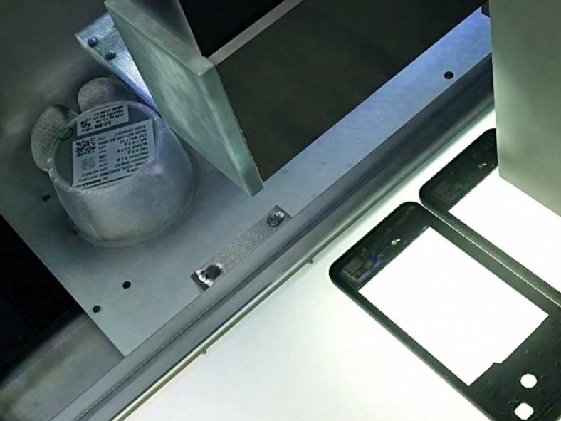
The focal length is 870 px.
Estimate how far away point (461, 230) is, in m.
0.564
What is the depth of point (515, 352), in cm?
51.2
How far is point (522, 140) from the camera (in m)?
0.439
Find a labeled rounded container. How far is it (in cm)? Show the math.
Location: (132, 162)
Edge pixels: (91, 109), (155, 237)
Size in the image = √((155 − 91)² + (237 − 109)²) = 143 px
Physical size ≈ 12.5 cm
Distance = focal length × physical size ÷ size in the image = 870 × 12.5 ÷ 143 = 76.0 cm
